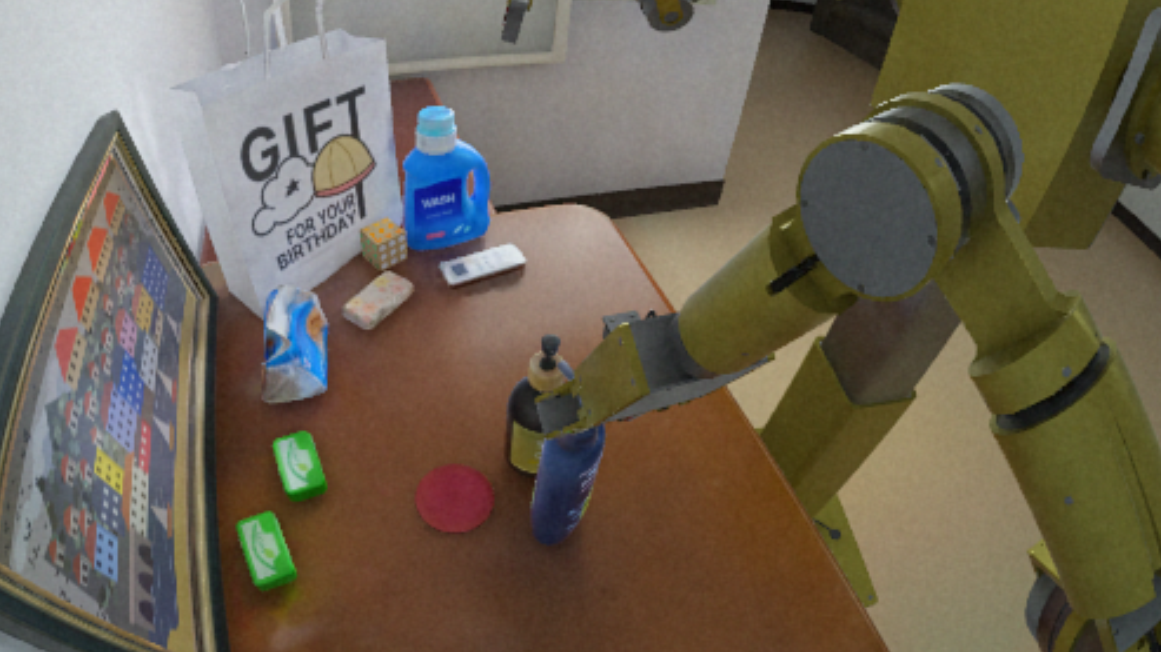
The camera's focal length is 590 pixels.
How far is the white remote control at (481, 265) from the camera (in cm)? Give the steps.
True size: about 13.9 cm
Endpoints: (442, 277), (522, 254)
Size in pixels = sqrt((522 - 442)^2 + (277 - 254)^2) = 83 px
Depth = focal length * true size / size in pixels = 590 * 13.9 / 83 = 98.8 cm
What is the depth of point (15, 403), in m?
0.312
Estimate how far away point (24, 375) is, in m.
0.337
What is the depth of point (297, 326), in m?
0.752
